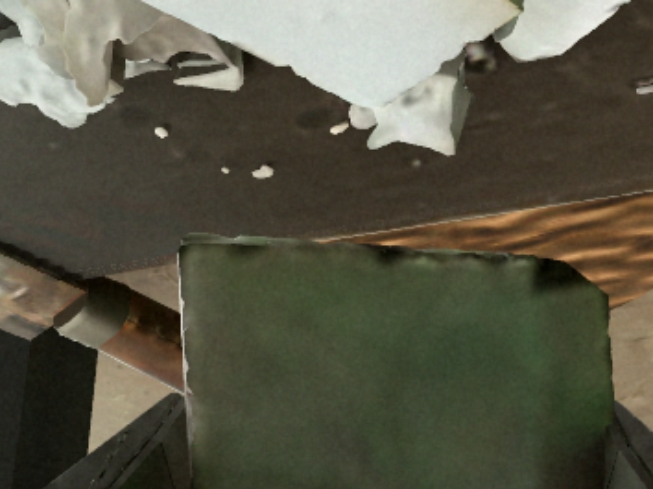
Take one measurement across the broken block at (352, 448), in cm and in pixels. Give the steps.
Real size ≈ 4.3 cm
Opposite edges: (188, 448), (605, 448)
Apparent size = 605 - 188 = 417 px
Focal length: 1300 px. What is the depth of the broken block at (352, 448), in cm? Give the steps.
Depth = focal length * real size / apparent size = 1300 * 4.3 / 417 = 13.4 cm
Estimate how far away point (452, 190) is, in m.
0.29
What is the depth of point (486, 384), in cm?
13.2
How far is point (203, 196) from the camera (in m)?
0.29
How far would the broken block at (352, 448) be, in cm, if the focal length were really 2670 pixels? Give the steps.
Depth = focal length * real size / apparent size = 2670 * 4.3 / 417 = 27.5 cm
